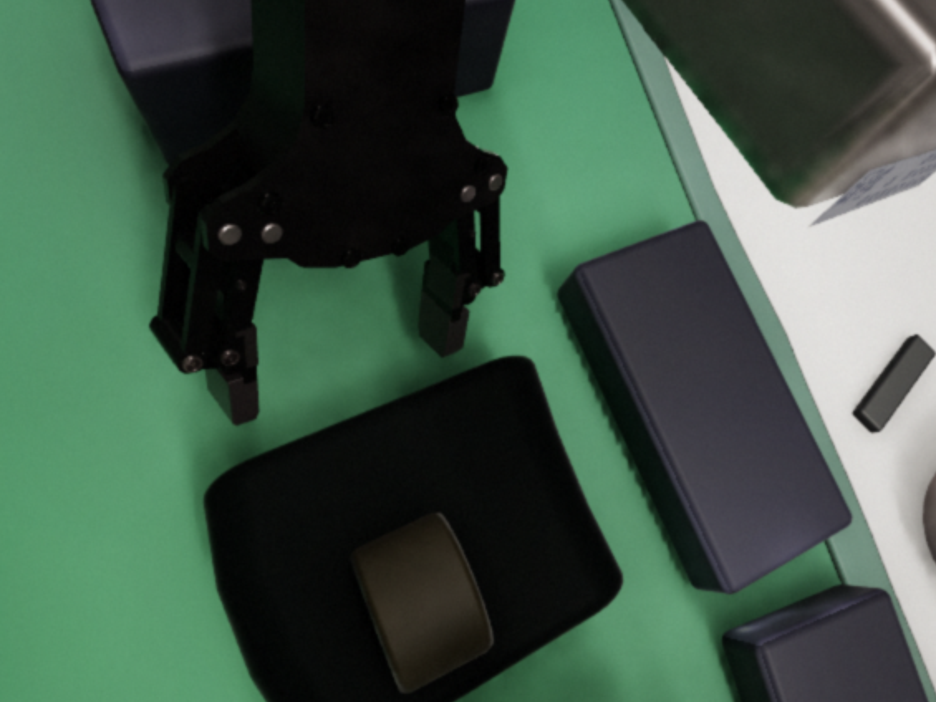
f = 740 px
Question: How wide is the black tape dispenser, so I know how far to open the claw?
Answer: 11.0 centimetres.

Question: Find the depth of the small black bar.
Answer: 33.5 centimetres.

